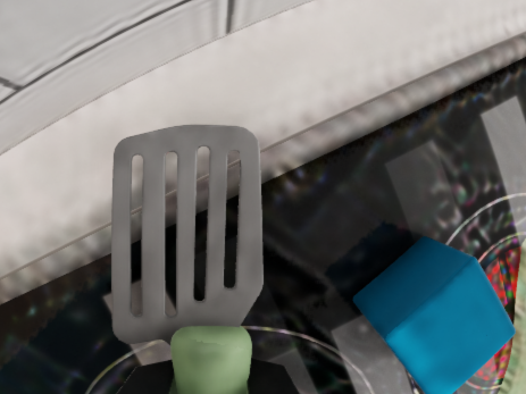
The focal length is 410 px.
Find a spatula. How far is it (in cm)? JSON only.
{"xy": [218, 367], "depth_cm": 7.8}
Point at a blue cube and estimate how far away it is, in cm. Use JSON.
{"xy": [452, 337], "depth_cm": 8.5}
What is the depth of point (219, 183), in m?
0.083
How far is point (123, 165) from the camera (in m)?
0.083
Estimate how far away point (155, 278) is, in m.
0.085
